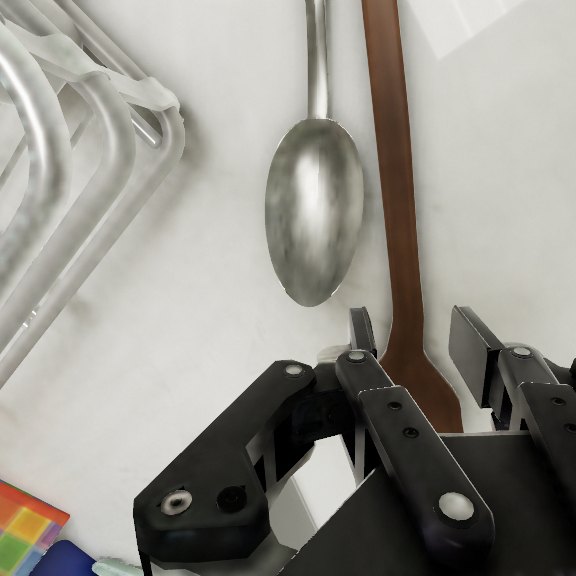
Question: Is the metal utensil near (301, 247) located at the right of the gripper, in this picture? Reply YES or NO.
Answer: NO

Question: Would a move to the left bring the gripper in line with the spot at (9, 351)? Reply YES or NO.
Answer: YES

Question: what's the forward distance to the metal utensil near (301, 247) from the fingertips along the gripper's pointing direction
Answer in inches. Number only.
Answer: 2.0

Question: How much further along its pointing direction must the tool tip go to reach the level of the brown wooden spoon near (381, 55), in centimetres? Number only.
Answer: 4.3

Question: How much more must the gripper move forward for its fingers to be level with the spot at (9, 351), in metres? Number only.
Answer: 0.074

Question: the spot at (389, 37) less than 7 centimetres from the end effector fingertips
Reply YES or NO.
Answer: NO

